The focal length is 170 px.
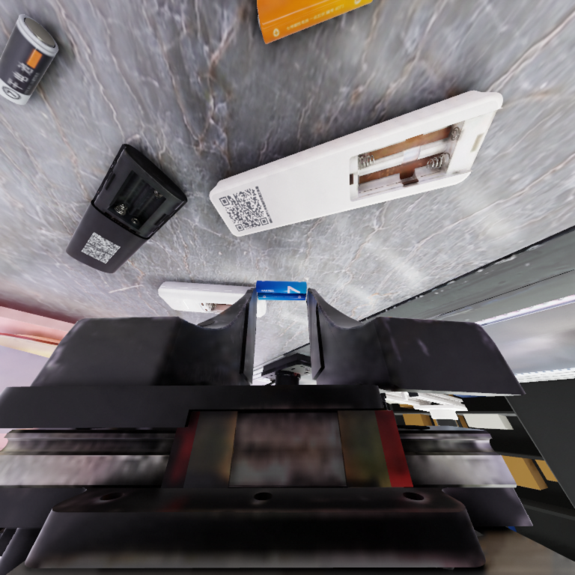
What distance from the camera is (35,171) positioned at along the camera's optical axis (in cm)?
12.3

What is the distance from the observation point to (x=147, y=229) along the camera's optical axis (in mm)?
141

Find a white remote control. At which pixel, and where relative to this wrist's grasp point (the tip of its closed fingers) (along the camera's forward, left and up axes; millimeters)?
[389, 174], offset (-39, -67, 68)

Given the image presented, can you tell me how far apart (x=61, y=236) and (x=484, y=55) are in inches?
13.05

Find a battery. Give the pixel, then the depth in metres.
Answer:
[19, 59], 0.076 metres

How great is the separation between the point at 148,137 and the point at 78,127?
0.135 feet

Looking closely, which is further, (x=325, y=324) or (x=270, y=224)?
(x=270, y=224)

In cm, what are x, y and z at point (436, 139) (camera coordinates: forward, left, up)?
(8.9, -7.9, 7.8)

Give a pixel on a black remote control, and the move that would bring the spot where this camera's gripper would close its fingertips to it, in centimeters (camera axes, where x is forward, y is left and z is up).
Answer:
(126, 227), offset (-0.2, 12.8, 4.9)

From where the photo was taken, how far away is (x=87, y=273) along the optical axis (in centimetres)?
21.4

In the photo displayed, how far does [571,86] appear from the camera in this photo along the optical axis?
7.9 centimetres

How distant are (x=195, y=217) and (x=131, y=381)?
0.148 meters

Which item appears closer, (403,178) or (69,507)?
(69,507)

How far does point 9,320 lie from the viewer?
0.904 ft

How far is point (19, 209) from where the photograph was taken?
14.8cm

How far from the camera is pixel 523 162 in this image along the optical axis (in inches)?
3.99

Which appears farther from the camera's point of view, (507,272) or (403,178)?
(507,272)

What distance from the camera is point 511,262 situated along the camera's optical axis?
0.512 ft

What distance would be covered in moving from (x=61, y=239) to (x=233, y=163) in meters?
0.208

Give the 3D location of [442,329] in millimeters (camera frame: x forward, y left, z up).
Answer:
(32, -30, -8)
